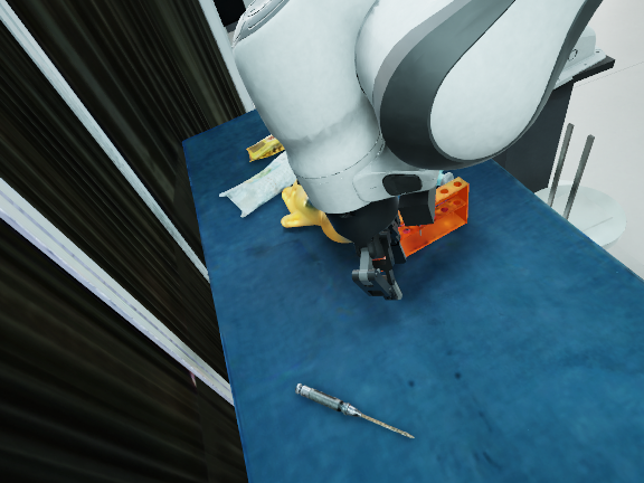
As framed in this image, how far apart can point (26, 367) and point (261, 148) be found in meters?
0.70

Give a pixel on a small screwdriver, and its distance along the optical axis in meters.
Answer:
(340, 405), 0.527 meters

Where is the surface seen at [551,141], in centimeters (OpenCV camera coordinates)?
(56.1, -24.6, 99.7)

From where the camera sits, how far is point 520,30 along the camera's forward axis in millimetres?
199

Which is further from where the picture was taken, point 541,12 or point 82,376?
point 82,376

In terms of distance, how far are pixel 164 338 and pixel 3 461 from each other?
1.326 feet

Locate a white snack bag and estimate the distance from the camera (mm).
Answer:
(246, 198), 857 mm

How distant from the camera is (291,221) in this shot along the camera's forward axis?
742 mm

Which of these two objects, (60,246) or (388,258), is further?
(60,246)

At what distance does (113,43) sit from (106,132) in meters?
0.21

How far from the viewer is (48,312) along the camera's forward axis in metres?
0.45

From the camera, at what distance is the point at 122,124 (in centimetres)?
98.0

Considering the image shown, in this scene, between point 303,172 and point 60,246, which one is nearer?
point 303,172

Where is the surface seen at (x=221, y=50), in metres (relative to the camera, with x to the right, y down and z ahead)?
(-0.317, -0.600, 1.217)

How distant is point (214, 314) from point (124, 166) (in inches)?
19.93

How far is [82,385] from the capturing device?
454mm

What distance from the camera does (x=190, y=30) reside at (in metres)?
1.11

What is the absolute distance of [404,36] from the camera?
223 millimetres

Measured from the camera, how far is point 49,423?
0.38m
